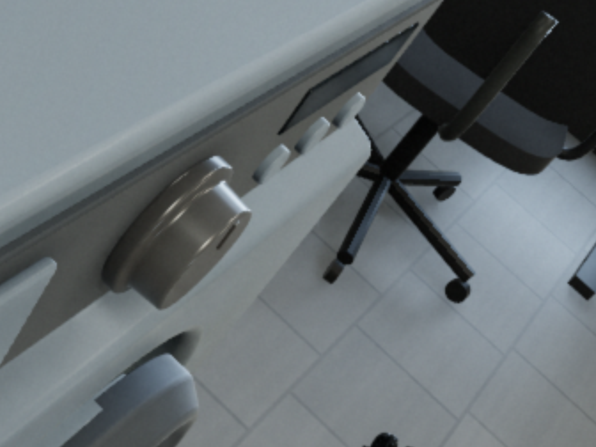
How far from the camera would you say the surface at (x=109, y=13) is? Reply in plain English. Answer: Roughly 10.6 inches from the viewpoint.
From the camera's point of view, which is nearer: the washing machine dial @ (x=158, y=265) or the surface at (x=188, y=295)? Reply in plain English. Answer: The closer one is the washing machine dial @ (x=158, y=265).
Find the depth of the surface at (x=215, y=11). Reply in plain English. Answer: 11.6 inches from the camera.
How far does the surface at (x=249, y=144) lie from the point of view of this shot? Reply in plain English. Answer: Depth: 13.4 inches.
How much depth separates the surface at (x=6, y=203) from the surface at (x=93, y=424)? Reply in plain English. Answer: About 5.9 inches further away.
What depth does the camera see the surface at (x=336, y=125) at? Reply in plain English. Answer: It's 17.1 inches away.
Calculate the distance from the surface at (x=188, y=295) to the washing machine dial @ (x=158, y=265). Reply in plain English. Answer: Best guess: 2.9 inches.
